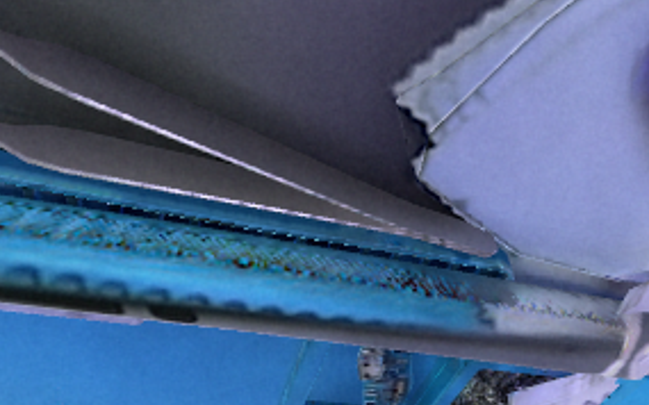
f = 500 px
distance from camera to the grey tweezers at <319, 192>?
0.083 meters.

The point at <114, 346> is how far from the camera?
0.127 meters.

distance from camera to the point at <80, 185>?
0.090 meters.

